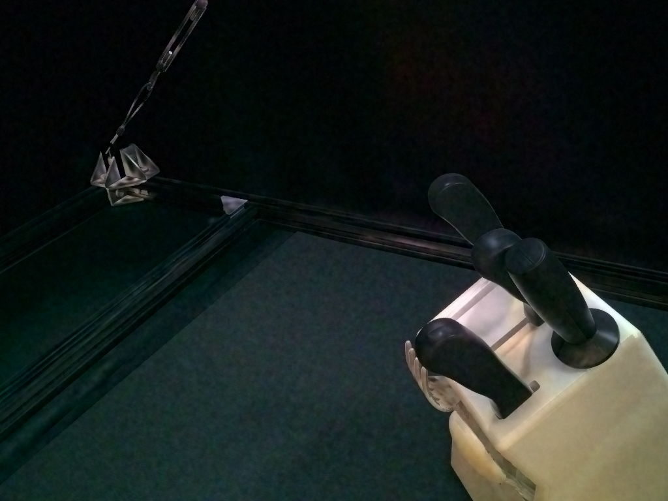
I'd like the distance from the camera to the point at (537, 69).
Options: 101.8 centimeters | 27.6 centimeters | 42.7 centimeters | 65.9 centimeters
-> 42.7 centimeters
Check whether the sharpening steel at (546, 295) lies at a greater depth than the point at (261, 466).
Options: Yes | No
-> No
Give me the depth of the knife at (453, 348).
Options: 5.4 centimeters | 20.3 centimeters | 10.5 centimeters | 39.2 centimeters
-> 20.3 centimeters
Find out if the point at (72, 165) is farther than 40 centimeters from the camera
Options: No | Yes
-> Yes
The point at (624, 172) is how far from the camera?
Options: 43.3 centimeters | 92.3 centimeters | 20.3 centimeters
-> 43.3 centimeters
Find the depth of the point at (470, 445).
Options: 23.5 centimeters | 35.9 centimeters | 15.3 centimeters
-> 23.5 centimeters
